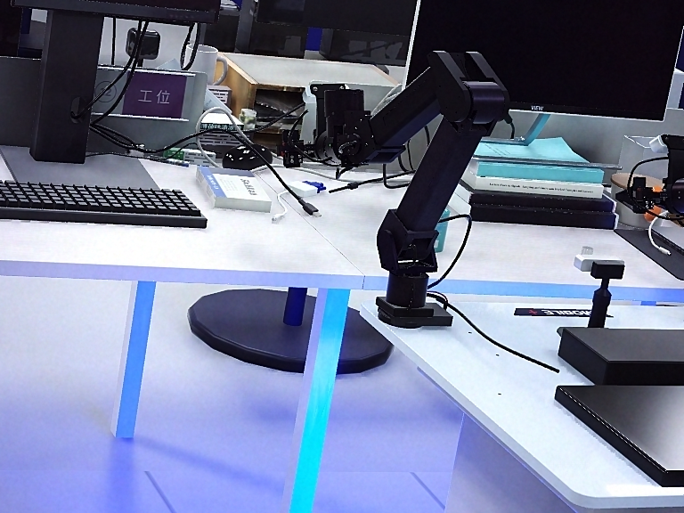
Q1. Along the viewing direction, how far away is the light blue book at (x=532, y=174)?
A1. 3.93 metres

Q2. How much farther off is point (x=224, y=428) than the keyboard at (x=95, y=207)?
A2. 1.27 metres

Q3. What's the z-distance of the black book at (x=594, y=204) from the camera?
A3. 3.96 metres

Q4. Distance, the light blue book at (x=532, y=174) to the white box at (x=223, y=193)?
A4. 0.59 metres

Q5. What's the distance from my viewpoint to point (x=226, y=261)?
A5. 3.41 metres

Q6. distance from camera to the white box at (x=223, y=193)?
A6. 3.70 metres

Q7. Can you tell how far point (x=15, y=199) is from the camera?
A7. 3.44 metres

